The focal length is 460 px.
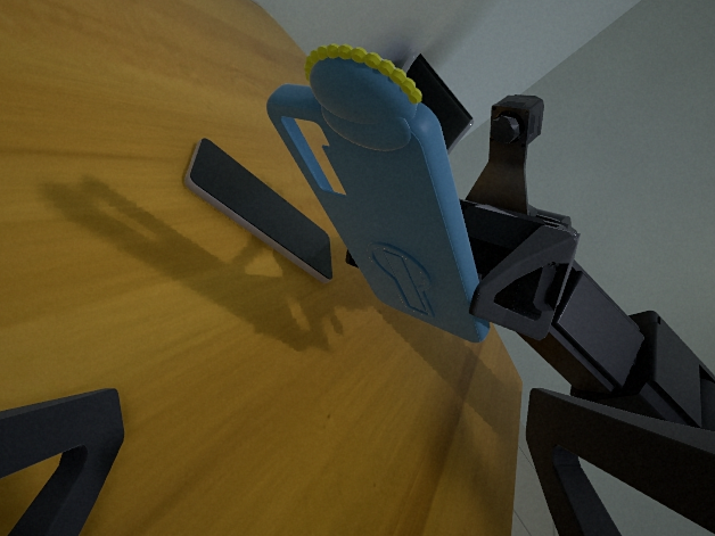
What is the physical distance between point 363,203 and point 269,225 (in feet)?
0.704

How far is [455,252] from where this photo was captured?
194mm

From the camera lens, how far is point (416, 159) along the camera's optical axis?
15.6 centimetres

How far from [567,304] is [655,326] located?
116mm

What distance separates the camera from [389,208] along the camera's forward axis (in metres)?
0.195

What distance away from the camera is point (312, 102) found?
168 mm

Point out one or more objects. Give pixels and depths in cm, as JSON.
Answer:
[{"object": "blue phone case", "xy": [358, 105], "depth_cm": 14.3}]

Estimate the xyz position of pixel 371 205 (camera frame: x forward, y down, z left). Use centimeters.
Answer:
(20.2, -2.8, -0.6)

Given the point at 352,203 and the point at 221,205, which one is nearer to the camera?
the point at 352,203

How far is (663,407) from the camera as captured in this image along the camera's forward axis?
420mm

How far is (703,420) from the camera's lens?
448 millimetres

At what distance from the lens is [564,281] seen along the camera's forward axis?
26.4 centimetres

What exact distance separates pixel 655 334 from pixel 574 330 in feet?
0.337

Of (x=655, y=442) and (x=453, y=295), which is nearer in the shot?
(x=655, y=442)

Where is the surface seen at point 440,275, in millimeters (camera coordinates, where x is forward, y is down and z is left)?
(220, 4, -40)

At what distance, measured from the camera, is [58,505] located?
91 millimetres

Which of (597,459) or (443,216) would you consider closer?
(597,459)

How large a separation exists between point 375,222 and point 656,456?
0.524 feet
